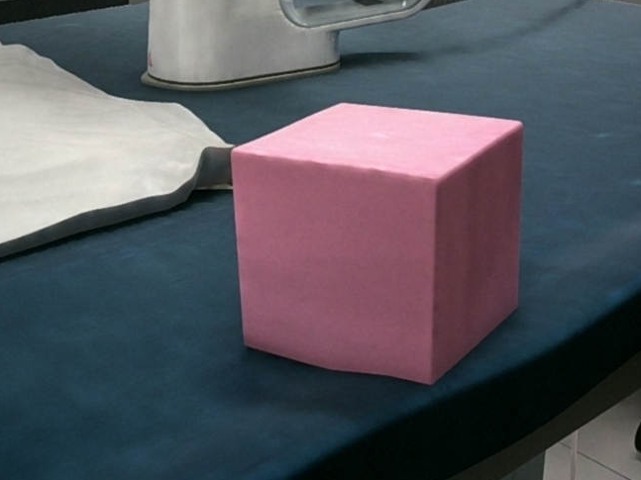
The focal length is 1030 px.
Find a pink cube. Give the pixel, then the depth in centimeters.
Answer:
(434,200), 28.7 centimeters

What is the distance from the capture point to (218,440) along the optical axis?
0.289 m

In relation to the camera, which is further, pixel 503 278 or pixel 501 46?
pixel 501 46

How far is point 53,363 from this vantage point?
33.7cm

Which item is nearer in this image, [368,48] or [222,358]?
[222,358]

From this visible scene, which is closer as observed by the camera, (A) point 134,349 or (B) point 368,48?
(A) point 134,349

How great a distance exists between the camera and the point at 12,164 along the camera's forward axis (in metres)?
0.472

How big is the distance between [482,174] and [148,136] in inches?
8.64

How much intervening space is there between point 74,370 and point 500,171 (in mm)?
151

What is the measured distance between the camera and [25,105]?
57.0 cm

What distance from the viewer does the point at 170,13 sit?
61.8 centimetres

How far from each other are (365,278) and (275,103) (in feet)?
1.028

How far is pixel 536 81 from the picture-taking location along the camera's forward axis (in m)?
0.646

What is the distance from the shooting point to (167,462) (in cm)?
28.1

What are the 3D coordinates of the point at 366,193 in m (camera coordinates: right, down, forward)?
(0.013, -0.013, 0.298)

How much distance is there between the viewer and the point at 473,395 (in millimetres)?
320

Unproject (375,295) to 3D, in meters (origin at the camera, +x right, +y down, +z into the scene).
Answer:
(0.017, 0.017, 0.309)

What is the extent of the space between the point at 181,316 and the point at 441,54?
400mm
